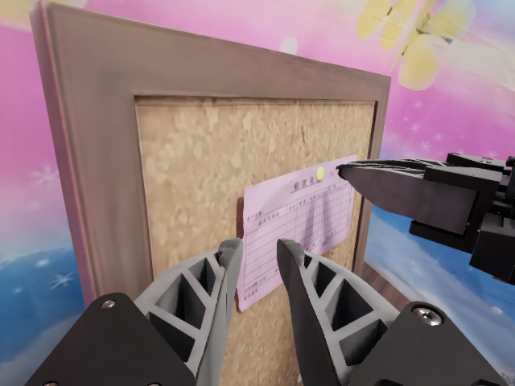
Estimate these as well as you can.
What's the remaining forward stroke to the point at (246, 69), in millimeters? 45
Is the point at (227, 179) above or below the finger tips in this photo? above
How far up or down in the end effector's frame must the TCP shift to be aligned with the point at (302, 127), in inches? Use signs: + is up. 1.8
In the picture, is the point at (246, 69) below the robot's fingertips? no
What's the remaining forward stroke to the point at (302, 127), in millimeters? 96
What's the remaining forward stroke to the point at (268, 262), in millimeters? 65
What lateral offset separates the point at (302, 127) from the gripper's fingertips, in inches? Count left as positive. -1.1
